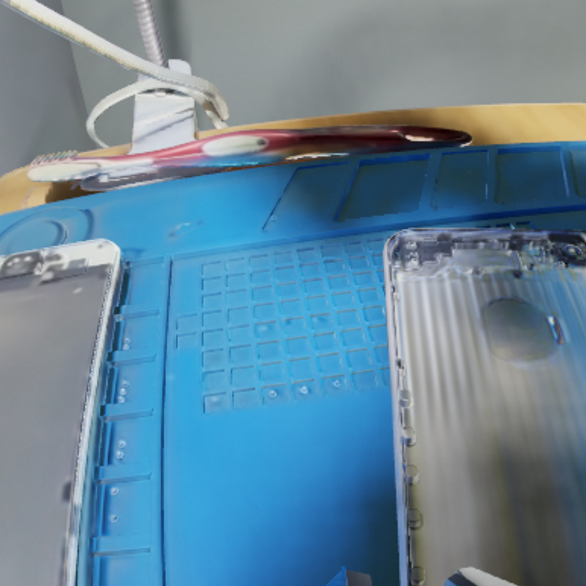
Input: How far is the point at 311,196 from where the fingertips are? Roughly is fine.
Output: 6 in
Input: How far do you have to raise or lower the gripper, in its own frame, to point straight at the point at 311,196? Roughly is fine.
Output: 1 in up
